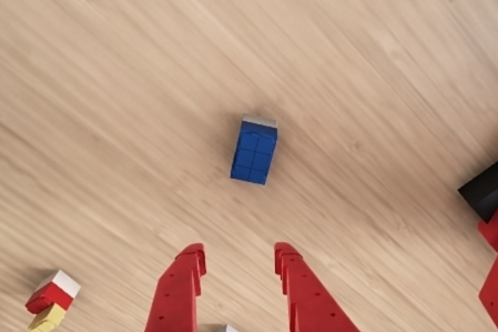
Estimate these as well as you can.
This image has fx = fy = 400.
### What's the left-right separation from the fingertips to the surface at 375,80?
right by 2.2 inches

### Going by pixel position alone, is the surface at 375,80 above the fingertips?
yes

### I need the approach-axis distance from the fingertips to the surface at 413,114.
around 1.6 inches

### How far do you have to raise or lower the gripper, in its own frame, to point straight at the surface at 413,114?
up by 1.7 inches

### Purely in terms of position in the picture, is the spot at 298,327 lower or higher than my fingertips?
lower

